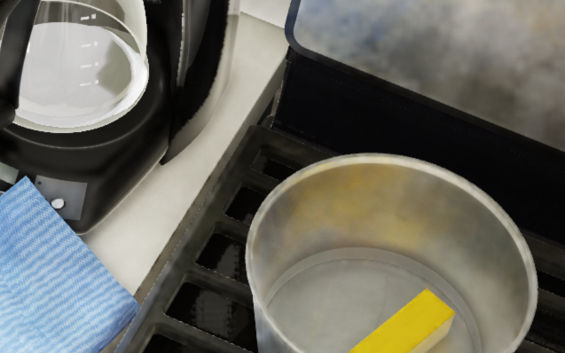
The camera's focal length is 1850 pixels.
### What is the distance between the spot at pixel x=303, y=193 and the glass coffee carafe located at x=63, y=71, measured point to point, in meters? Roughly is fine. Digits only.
0.2

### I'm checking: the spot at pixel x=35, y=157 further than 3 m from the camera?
No

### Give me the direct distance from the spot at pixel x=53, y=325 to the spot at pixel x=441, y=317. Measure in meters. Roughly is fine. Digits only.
0.3

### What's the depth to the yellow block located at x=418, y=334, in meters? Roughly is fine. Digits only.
1.2

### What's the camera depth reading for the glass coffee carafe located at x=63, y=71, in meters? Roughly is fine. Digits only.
1.3

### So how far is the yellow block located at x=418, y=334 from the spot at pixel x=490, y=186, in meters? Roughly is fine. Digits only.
0.2

